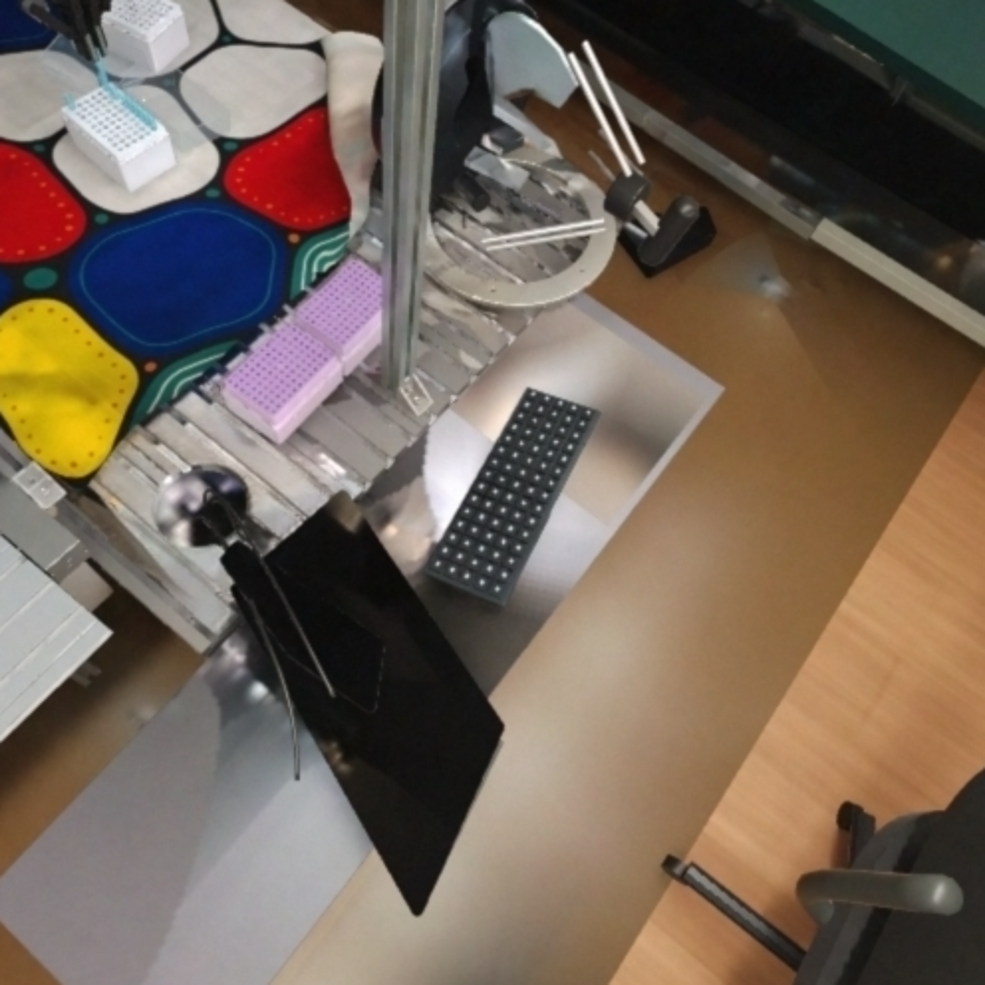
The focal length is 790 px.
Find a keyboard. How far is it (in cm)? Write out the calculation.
Position in the image: (515, 463)
Endpoints: (476, 474), (551, 512)
Size in pixels = sqrt((551 - 476)^2 + (512 - 474)^2) = 84 px
Real size ≈ 10.3 cm
Distance = focal length * real size / size in pixels = 790 * 10.3 / 84 = 96.9 cm
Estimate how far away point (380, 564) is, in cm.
85.8
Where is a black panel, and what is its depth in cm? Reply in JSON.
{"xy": [356, 676], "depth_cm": 78.6}
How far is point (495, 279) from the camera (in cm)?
105.0
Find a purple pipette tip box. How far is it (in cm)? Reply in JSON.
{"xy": [354, 310], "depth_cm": 93.2}
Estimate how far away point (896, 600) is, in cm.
173.7
